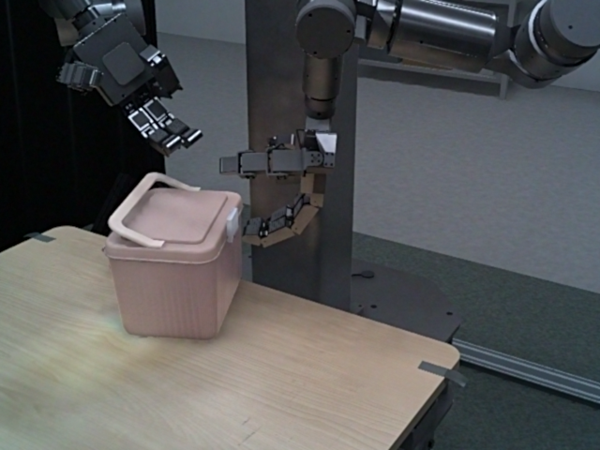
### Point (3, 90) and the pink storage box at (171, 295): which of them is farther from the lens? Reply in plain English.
My answer is point (3, 90).

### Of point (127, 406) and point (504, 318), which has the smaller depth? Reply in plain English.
Point (127, 406) is the nearer one.

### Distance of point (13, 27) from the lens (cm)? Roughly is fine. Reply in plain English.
It's about 240 centimeters away.

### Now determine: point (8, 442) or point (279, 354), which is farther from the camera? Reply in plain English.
Point (279, 354).

